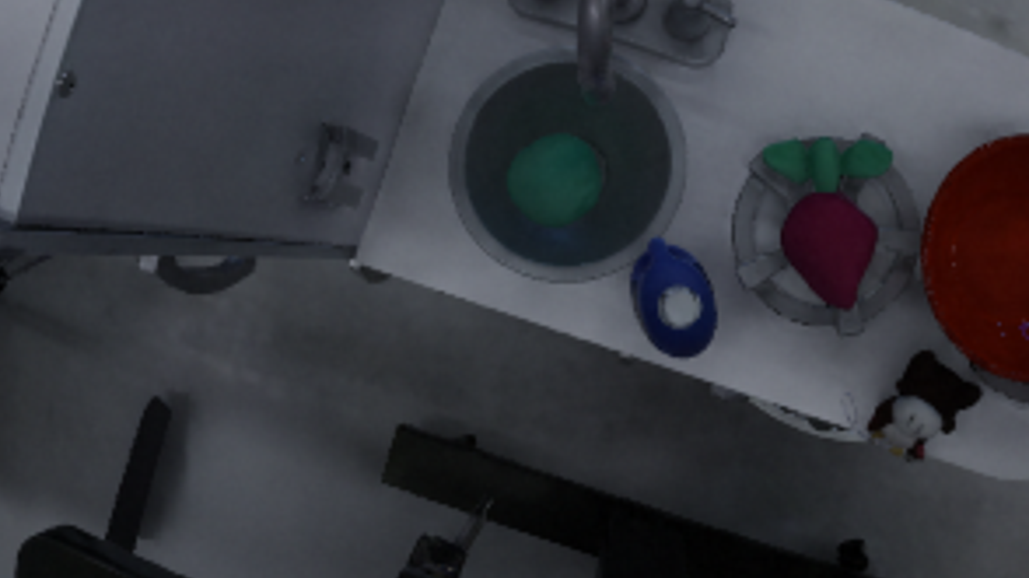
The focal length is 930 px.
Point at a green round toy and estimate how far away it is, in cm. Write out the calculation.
Location: (544, 187)
Edges: (511, 202), (598, 159)
Size in the image = √((598 − 511)² + (202 − 159)²) = 97 px
True size ≈ 6.9 cm
Depth = focal length × true size ÷ size in the image = 930 × 6.9 ÷ 97 = 66.2 cm
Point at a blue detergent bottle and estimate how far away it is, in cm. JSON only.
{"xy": [652, 278], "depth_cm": 53.3}
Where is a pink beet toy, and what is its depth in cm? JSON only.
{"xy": [813, 229], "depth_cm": 57.2}
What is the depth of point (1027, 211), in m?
0.595
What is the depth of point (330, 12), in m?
0.444
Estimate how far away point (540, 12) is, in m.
0.597
